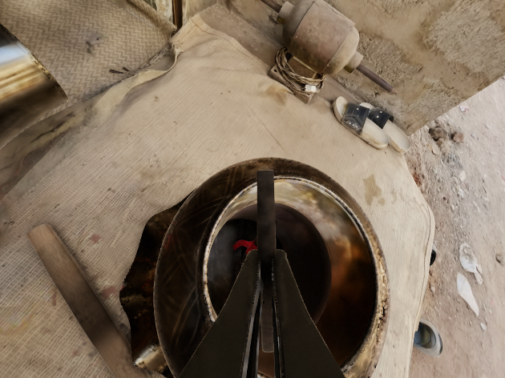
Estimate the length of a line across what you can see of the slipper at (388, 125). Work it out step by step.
Actual span ~ 21.4 cm
Opposite edges: (370, 104), (408, 150)
Span in pixels = sqrt((408 - 370)**2 + (150 - 104)**2) = 60 px
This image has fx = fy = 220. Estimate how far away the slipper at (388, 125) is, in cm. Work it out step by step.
Depth = focal length * actual span / span in pixels = 220 * 21.4 / 60 = 78.5 cm
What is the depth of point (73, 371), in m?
0.331
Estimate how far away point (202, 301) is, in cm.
13.3
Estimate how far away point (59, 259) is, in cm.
36.4
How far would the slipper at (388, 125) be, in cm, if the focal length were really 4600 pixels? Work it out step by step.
Depth = focal length * actual span / span in pixels = 4600 * 21.4 / 60 = 1640.7 cm
